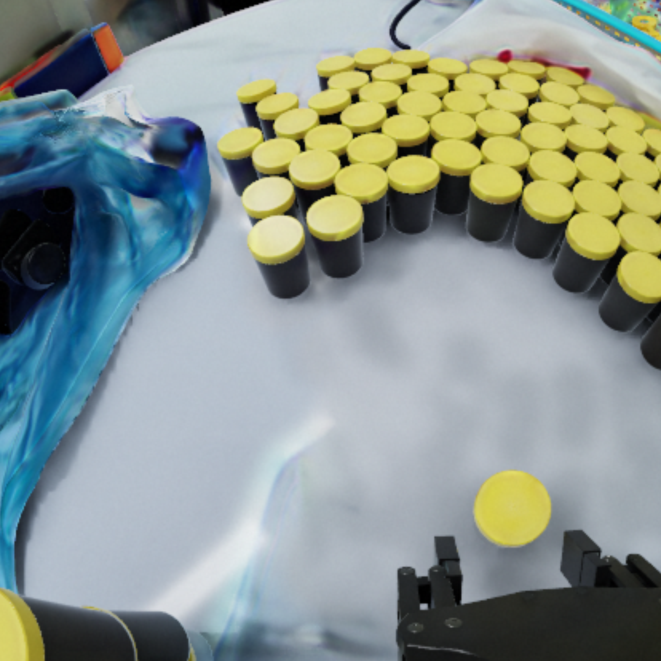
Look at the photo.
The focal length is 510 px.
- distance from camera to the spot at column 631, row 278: 243 millimeters.
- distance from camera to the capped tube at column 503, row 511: 188 millimeters.
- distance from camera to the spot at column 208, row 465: 266 millimeters.
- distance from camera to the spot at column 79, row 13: 526 millimeters.
